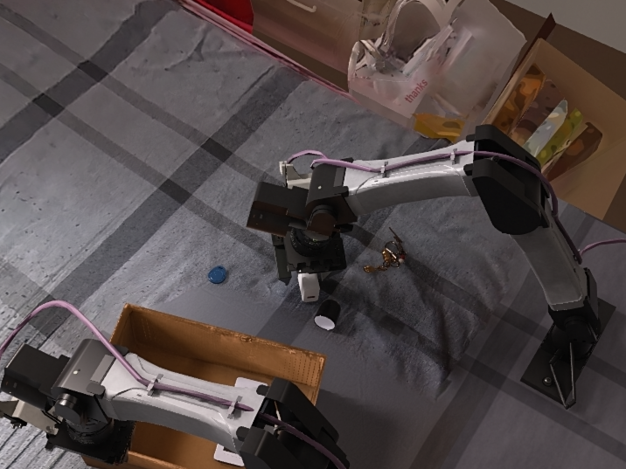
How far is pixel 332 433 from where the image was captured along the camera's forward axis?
41.28 inches

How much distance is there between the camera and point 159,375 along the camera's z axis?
3.405ft

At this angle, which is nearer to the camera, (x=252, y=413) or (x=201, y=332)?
(x=252, y=413)

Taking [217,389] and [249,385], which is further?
[249,385]

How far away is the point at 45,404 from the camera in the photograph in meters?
1.123

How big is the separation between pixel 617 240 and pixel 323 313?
46.9cm

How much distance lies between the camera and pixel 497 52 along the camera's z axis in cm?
231.8

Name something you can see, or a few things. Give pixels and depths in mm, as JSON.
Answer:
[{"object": "snack pack", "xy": [573, 122], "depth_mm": 2076}, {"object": "white charger block", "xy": [311, 288], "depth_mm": 1537}, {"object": "black round cap", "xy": [323, 314], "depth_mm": 1512}]

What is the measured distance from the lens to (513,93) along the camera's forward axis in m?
2.150

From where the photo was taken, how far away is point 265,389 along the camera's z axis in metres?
1.008

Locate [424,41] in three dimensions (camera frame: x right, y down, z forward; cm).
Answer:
(28.7, -49.7, 249.2)

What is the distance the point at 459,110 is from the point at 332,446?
122.0 centimetres

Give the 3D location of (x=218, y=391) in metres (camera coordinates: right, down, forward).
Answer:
(-0.099, 0.165, 1.017)

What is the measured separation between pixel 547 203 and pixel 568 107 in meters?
0.969

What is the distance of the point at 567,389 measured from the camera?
147.3 centimetres

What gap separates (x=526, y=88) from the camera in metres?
2.160

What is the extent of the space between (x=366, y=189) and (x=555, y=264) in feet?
0.951

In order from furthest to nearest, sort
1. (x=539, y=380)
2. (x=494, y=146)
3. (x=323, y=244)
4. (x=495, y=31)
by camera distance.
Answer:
(x=495, y=31), (x=539, y=380), (x=323, y=244), (x=494, y=146)
